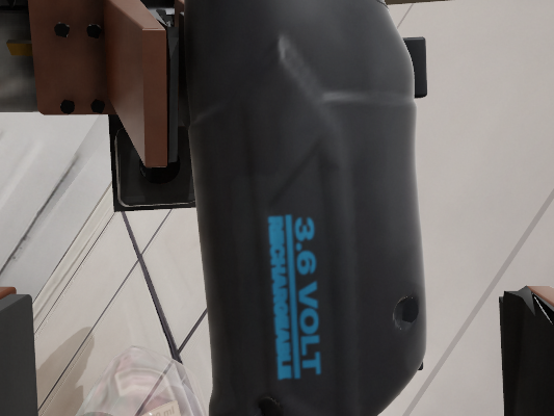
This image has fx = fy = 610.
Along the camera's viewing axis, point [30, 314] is 9.4 cm out.
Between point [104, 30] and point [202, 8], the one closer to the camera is point [202, 8].
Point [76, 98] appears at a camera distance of 17.1 cm.
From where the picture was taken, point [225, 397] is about 12.2 cm away.
